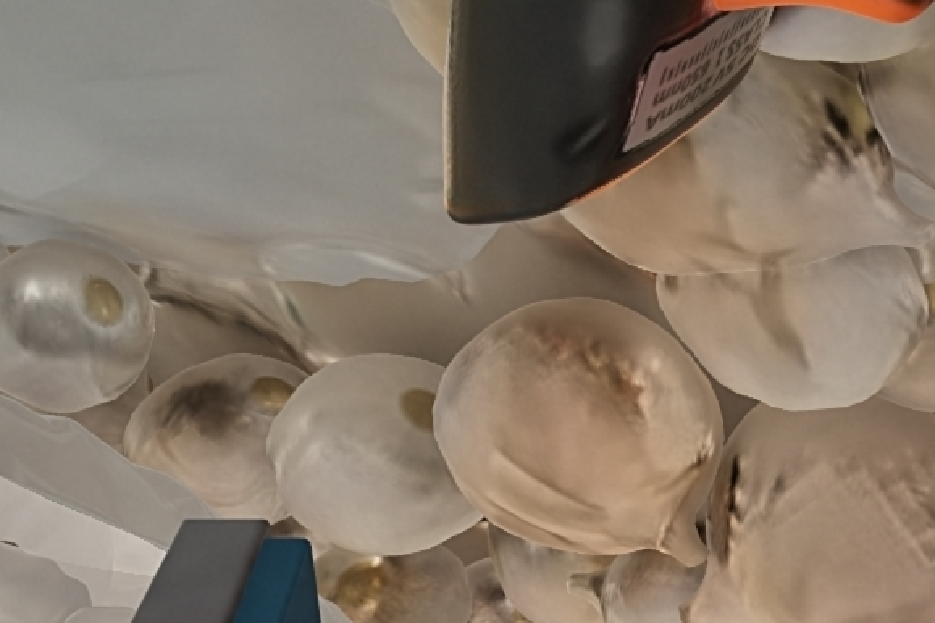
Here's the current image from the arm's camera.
The garlic bulb @ column 646, row 425 measures 2.5 inches across.
By my estimate, the heaped garlic bulb @ column 58, row 355 is 16.1 inches from the camera.
From where the picture was taken, the garlic bulb @ column 646, row 425 is about 13.2 inches away.
distance from the heaped garlic bulb @ column 58, row 355 to the garlic bulb @ column 646, row 425 is roughly 6.6 inches
